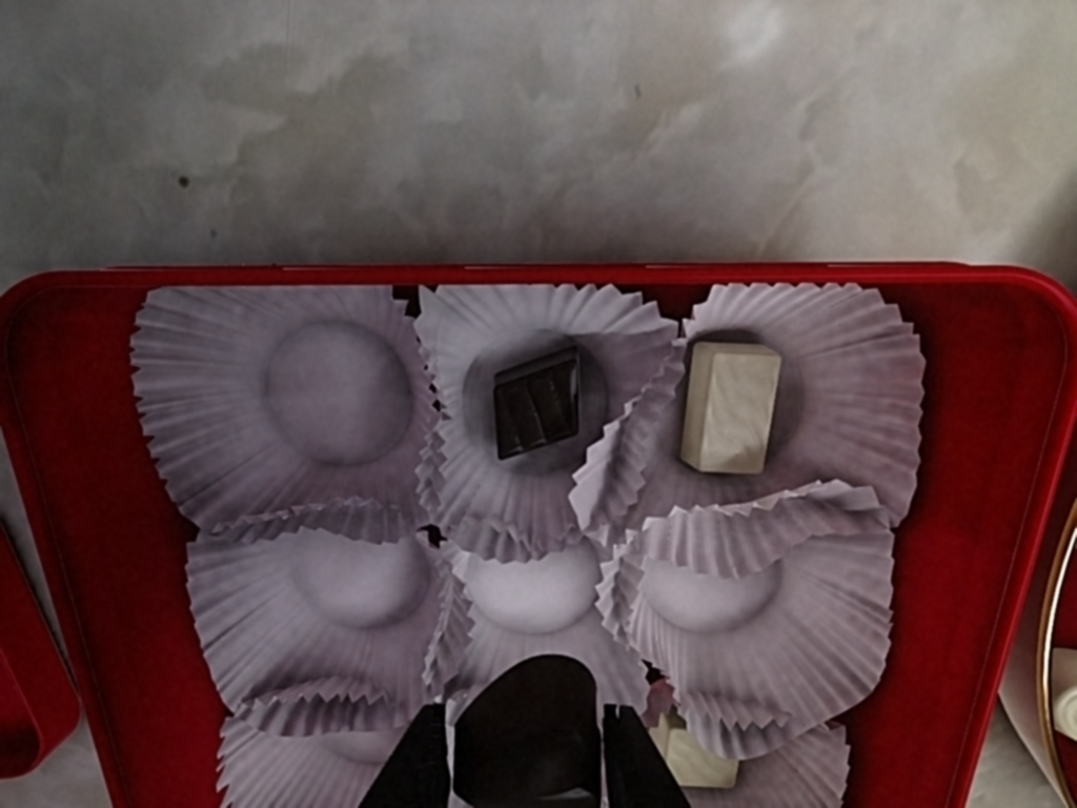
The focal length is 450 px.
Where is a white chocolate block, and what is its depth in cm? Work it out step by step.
Location: (719, 376)
Endpoints: (723, 472), (738, 344)
Span in pixels = √((738 − 723)² + (472 − 344)²) = 129 px
True span ≈ 3.5 cm
Depth = focal length × true span / span in pixels = 450 × 3.5 / 129 = 12.2 cm
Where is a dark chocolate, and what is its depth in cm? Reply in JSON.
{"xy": [522, 752], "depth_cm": 7.0}
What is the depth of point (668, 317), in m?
0.129
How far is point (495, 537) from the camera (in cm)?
12.3
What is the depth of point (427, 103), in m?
0.120
